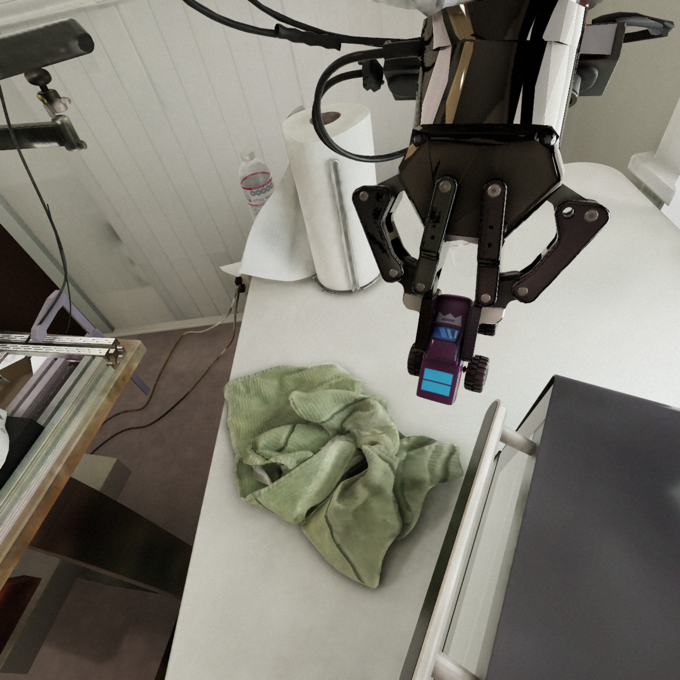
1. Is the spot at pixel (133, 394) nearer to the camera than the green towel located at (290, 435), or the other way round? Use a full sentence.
From the camera's viewpoint, the closer of the green towel located at (290, 435) and the spot at pixel (133, 394) is the green towel located at (290, 435).
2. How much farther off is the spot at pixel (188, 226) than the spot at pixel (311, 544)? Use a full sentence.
The spot at pixel (188, 226) is farther from the camera than the spot at pixel (311, 544) by 106.9cm.
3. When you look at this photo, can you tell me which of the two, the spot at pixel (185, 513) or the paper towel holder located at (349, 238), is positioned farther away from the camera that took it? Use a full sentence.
Looking at the spot at pixel (185, 513) and the paper towel holder located at (349, 238), the one further back is the spot at pixel (185, 513).
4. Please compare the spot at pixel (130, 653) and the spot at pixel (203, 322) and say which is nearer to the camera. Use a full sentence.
Checking the spot at pixel (130, 653) against the spot at pixel (203, 322), the one with less depth is the spot at pixel (130, 653).
